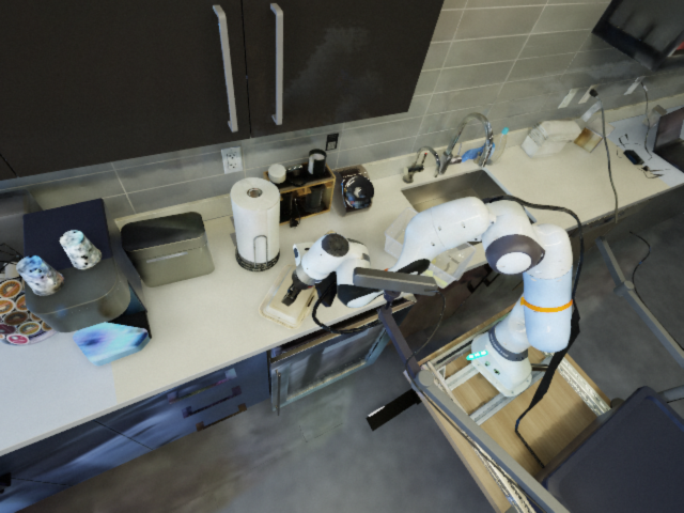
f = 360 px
<question>What's the camera's distance to the white package near (545,145)? Tell me briefly.</question>
<answer>194.3 centimeters or so.</answer>
<question>The jar near (337,204) is how far from the camera? Answer in a sentence.</question>
<answer>It's about 148.4 centimeters away.</answer>
<question>From the camera's viewpoint, is the wooden shelf organizer near (325,179) closer in than the white paper towel roll near (248,212)? (yes/no)</question>
<answer>No</answer>
<question>Of the spot at pixel (88,344) and the speckled cup near (44,283), is the latter farther from the camera? (yes/no)</question>
<answer>No</answer>
<question>How far from the camera would you say the spot at pixel (307,277) is? Answer in a sentence.</question>
<answer>The spot at pixel (307,277) sits about 97.4 centimeters away.</answer>
<question>The spot at pixel (644,407) and the spot at pixel (224,99): which of them is farther from the lens? Answer in a sentence.</question>
<answer>That's the spot at pixel (644,407).</answer>
<question>Find the real distance, not the image one, between the white package near (545,145) and the jar near (337,204). Answer in a sentence.</question>
<answer>My estimate is 127.7 centimeters.</answer>
<question>is the spot at pixel (512,271) closer than 100 centimeters to the camera
(yes/no)</question>
<answer>Yes</answer>
